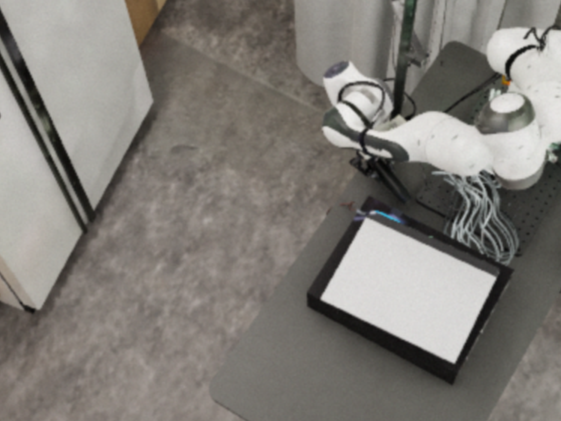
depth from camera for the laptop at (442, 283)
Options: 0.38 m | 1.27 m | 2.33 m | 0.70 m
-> 2.33 m
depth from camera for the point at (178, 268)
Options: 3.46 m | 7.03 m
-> 3.46 m
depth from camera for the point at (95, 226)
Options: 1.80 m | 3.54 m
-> 3.54 m
